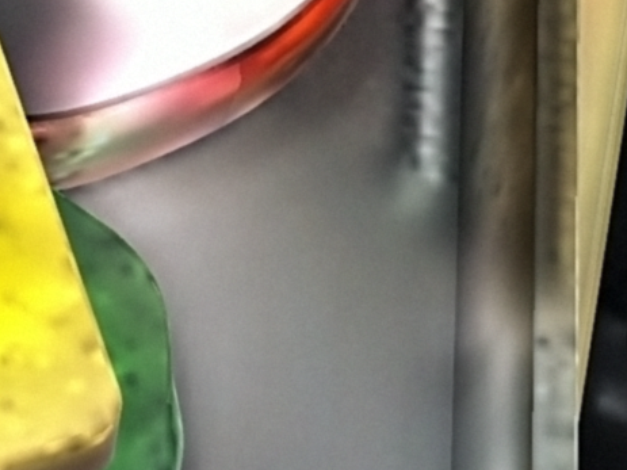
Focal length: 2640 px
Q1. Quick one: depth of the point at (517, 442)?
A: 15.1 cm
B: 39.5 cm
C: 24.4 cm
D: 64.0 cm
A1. B

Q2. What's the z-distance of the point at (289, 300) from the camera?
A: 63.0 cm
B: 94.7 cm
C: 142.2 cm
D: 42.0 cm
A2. D

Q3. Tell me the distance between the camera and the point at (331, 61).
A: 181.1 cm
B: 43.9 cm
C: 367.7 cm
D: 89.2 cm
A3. B

